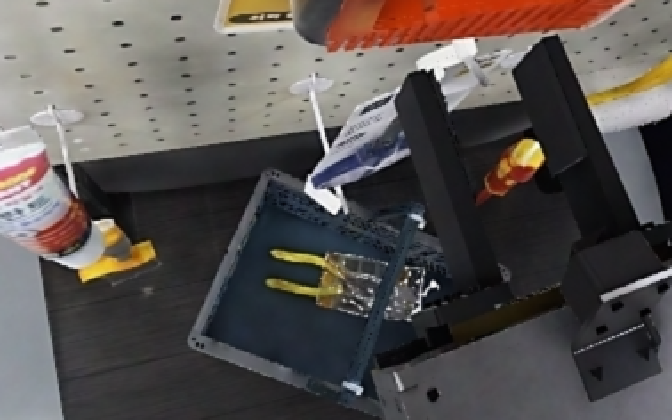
Quick one: depth of the paint roller @ x=630, y=102 in cm? Use a full sentence. -> The camera is separated from the paint roller @ x=630, y=102 by 42.9 centimetres.
What's the distance between the blue scissors @ x=370, y=123 and the paint roller @ x=630, y=102 in cm? Use a full sentence. -> A string stretched from the blue scissors @ x=370, y=123 to the paint roller @ x=630, y=102 would measure 20.0 centimetres.
If you measured from the camera, would the blue scissors @ x=370, y=123 or the yellow pliers @ x=338, y=287 be closer? Use a full sentence. -> Looking at the blue scissors @ x=370, y=123 and the yellow pliers @ x=338, y=287, what sits nearer the lens is the blue scissors.
Tell me how far into the scene the crate @ x=256, y=308 sits, measured from the camera. (Unit: cm) Use a full sentence. -> From where the picture was taken, the crate @ x=256, y=308 is about 88.1 centimetres away.
Let me know the depth of point x=253, y=310. (Unit: cm) Use a full sentence. -> From the viewpoint of this photo, point x=253, y=310 is 88.0 centimetres away.
Any idea how far the crate @ x=256, y=308 is from the yellow pliers @ x=338, y=287 in cm? Use a full sentence. -> The 3D distance between the crate @ x=256, y=308 and the yellow pliers @ x=338, y=287 comes to 10.3 centimetres.
Find the distance between point x=292, y=130 and the camera. (Unit: cm) Tell me briefly. -> Looking through the camera, point x=292, y=130 is about 65.1 centimetres away.
